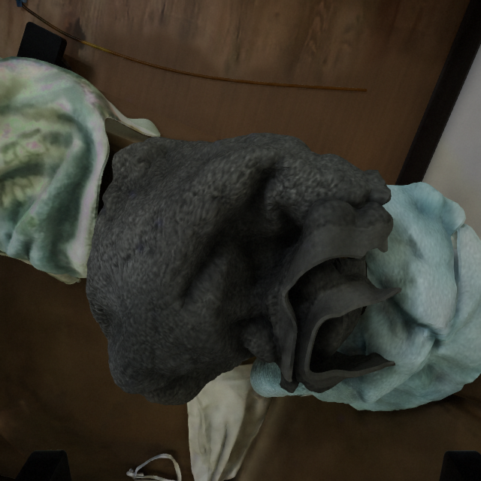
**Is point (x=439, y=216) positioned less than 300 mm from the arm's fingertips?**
Yes

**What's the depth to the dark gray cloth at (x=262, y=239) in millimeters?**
About 232 mm

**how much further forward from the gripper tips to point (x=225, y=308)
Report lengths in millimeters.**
About 104 mm

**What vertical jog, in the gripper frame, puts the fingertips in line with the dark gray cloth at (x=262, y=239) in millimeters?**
12 mm up

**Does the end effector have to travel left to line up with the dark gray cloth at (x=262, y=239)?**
No

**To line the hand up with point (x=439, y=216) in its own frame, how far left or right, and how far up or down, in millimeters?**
142 mm right, 14 mm up

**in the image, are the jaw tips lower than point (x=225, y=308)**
Yes

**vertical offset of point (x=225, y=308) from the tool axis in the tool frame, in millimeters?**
16 mm down

